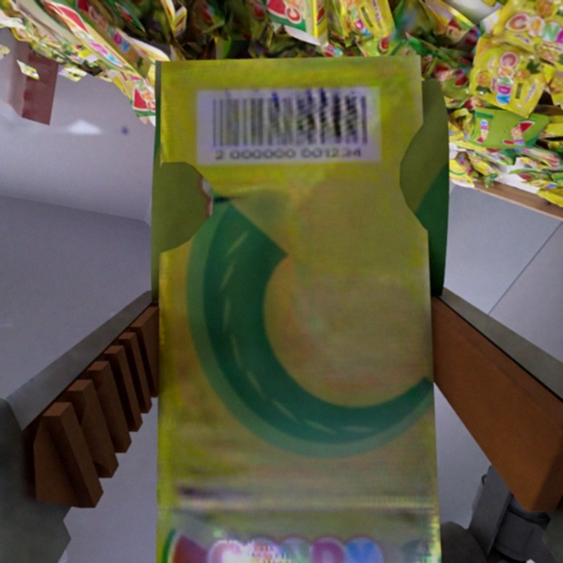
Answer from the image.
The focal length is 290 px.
Seen from the camera, the surface at column 445, row 113 lies at a depth of 60 millimetres.
The range from the camera to the green candy packet at column 492, row 126 is 292 millimetres.
From the green candy packet at column 492, row 126 to the surface at column 553, row 201 it is 290 millimetres.
Relative to the camera, the surface at column 553, row 201 sits at a depth of 470 millimetres.
In this photo, of the surface at column 304, row 318 and the surface at column 501, row 227, the one closer to the camera is the surface at column 304, row 318.
Checking the surface at column 337, row 9 against the surface at column 479, row 303, the farther from the camera turns out to be the surface at column 479, row 303.
